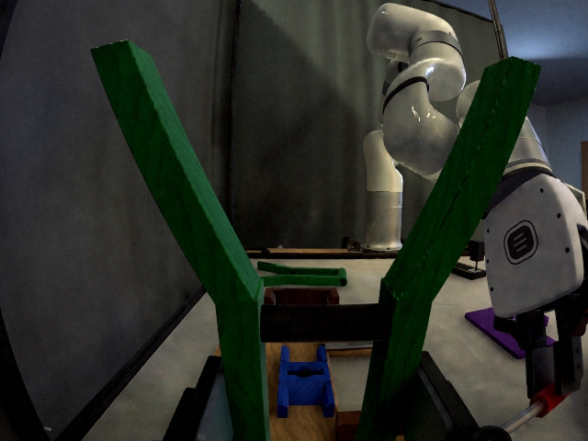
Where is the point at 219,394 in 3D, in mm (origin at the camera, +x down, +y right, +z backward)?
(51, -22, -76)

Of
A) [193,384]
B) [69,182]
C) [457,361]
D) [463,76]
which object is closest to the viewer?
[193,384]

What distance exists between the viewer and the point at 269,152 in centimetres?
108.9

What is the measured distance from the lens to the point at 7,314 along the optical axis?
24.3 centimetres

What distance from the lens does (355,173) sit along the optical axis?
3.693 feet

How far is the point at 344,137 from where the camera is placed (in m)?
1.113

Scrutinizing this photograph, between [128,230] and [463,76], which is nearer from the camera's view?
[463,76]

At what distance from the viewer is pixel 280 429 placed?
0.584 ft

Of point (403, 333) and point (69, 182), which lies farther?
point (69, 182)

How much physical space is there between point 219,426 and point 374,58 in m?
1.298

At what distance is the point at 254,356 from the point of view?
8.2 centimetres

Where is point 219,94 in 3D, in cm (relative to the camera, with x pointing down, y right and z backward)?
(-47.6, -28.2, -104.4)

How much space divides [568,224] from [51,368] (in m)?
0.607

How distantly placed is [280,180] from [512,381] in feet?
3.220

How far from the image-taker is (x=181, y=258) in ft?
2.721

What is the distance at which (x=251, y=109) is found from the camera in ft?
3.509

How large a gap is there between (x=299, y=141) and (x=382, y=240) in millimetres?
533
